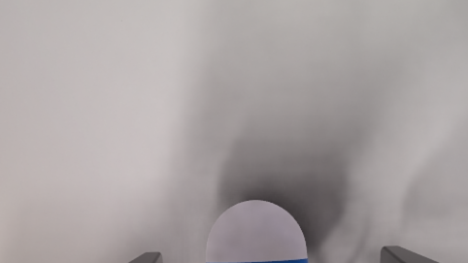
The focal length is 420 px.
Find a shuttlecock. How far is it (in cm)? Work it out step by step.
Pixel: (241, 251)
Edges: (206, 252), (306, 252)
Size in pixels = 306 - 206 = 100 px
Real size ~ 2.5 cm
Distance from the camera = focal length * real size / size in pixels = 420 * 2.5 / 100 = 10.5 cm
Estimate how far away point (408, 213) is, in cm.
12.2
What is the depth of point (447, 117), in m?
0.123
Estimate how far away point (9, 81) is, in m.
0.135
